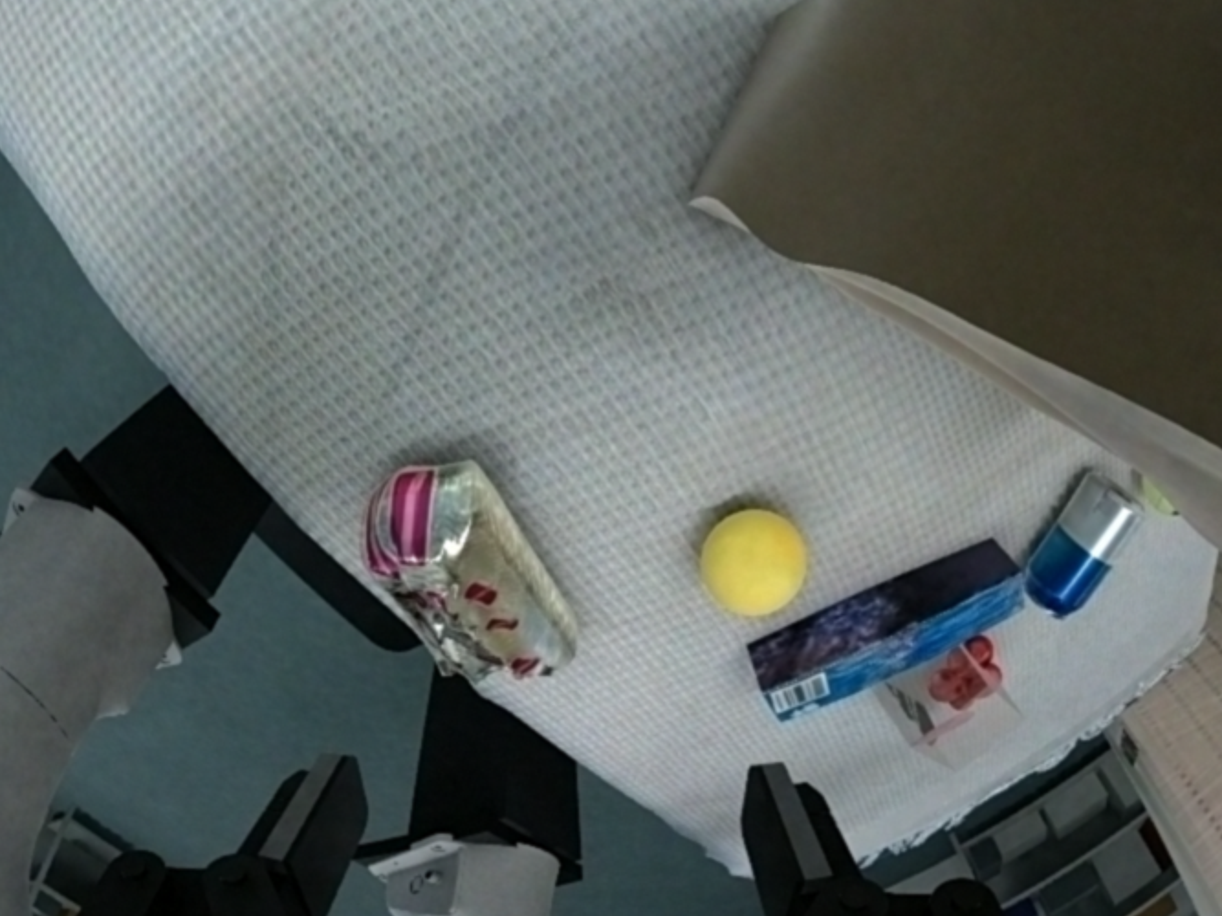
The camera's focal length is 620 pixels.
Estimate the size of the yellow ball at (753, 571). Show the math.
Physical span ≈ 6.1 cm
Edge pixels: (753, 509), (753, 615)
Span in the image = 615 − 509 = 106 px
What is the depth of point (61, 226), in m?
0.267
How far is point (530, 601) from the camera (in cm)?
33.6
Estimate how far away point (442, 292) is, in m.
0.305
